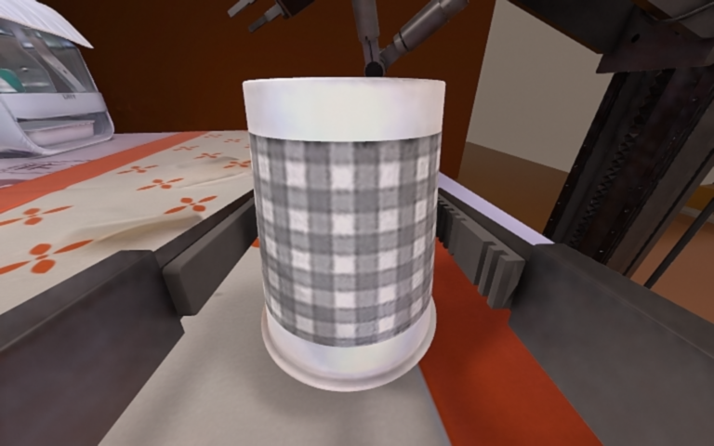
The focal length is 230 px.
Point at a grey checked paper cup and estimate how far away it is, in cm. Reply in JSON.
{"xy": [313, 145], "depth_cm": 4.8}
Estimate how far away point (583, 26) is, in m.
0.354
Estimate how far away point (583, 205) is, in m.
0.488
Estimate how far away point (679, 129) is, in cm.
31.9
